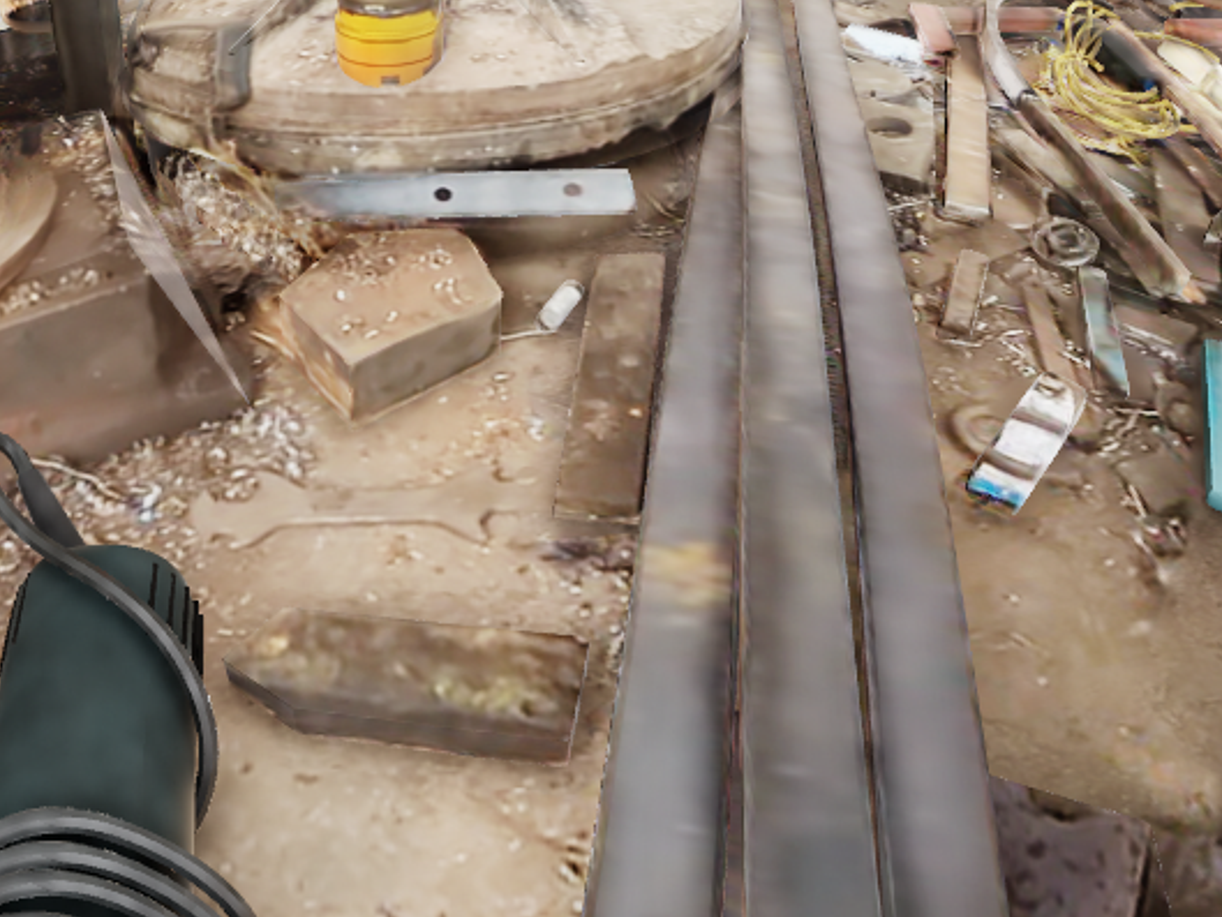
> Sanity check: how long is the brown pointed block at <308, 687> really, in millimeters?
120
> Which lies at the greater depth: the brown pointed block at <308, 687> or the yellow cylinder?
yellow cylinder
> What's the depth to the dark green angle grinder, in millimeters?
255
